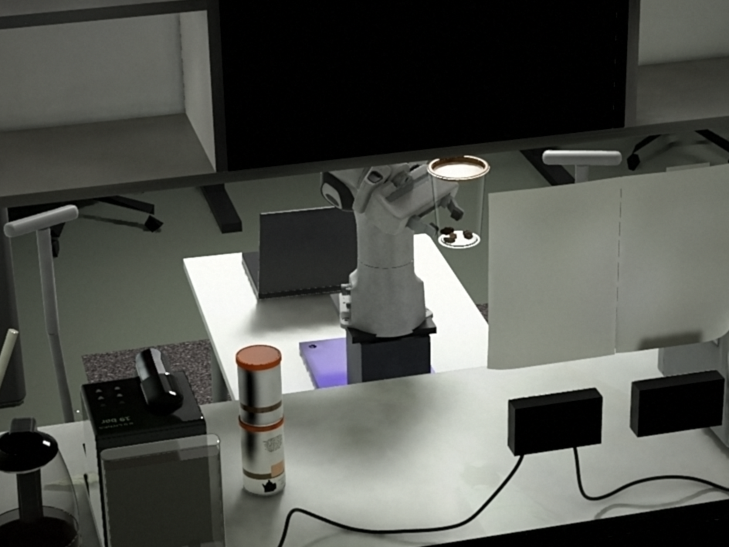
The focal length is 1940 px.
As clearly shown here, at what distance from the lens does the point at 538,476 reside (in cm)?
330.1

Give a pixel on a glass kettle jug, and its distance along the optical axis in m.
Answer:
(33, 501), 2.926 m

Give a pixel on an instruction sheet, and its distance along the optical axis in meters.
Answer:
(659, 283), 3.013 meters

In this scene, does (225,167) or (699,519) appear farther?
(699,519)

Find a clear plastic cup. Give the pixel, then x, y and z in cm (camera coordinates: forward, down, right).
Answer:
(466, 196), at (323.0, -12.8, 17.0)

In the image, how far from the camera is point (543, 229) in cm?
292.5

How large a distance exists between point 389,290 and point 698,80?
89.8 cm

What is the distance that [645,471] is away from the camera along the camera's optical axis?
130.23 inches

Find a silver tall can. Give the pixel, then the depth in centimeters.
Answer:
(262,460), 323.0 centimeters

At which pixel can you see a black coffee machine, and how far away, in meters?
[155, 406], 3.045 meters

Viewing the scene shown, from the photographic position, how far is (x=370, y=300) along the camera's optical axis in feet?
12.370

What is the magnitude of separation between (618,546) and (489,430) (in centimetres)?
36.0

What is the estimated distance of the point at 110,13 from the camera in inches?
103.45

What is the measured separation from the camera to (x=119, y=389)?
3.107 m

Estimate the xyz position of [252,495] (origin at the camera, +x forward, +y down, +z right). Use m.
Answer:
(3.263, 0.373, -0.187)

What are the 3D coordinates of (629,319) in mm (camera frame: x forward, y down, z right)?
(3027, 71, 413)

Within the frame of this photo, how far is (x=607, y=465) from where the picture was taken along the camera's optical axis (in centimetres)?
332.9

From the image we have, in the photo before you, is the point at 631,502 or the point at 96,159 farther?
the point at 631,502

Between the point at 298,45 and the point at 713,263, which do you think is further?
the point at 713,263

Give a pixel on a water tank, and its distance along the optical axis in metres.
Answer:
(139, 492), 2.979 metres

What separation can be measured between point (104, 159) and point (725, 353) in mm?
1135

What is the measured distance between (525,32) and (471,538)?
2.756 feet

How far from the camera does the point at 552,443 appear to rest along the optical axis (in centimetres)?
304.6
